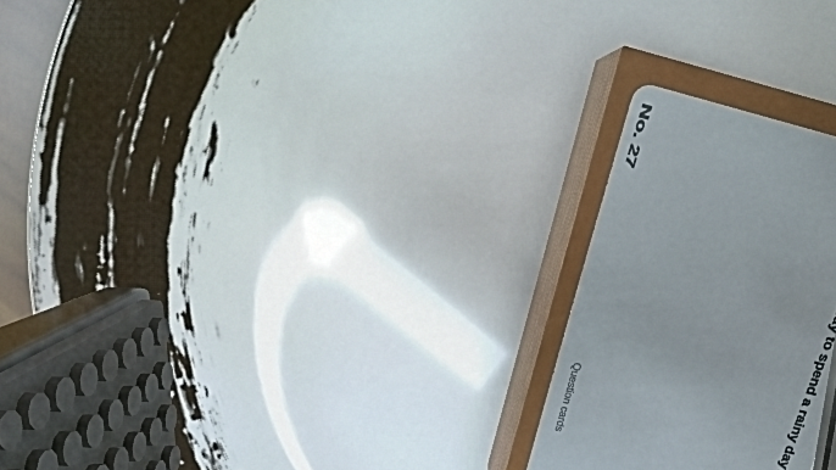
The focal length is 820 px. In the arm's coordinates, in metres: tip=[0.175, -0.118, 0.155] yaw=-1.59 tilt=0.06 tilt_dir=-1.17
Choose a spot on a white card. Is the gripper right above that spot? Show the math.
White card: pixel (640, 395)
Going straight down, the gripper lands at: (494, 262)
Gap right in the image ≈ 0.028 m
Gap up in the image ≈ -0.018 m
Image right, in the arm's axes = (cos(yaw), sin(yaw)) = (cos(-1.59), sin(-1.59)) = (-0.019, -1.000)
Image up, in the arm's axes = (-sin(yaw), cos(yaw)) = (1.000, -0.019)
Move = gap right × image right + gap up × image up = 0.028 × (-0.019, -1.000) + (-0.018) × (1.000, -0.019) = (-0.019, -0.028) m
New position = tip + move = (0.175, -0.118) + (-0.019, -0.028) = (0.156, -0.146) m
Distance to move = √((-0.019)² + (-0.028)²) = 0.034 m
Lined up (within 0.02 m)? 0.034 ≥ 0.02, so no
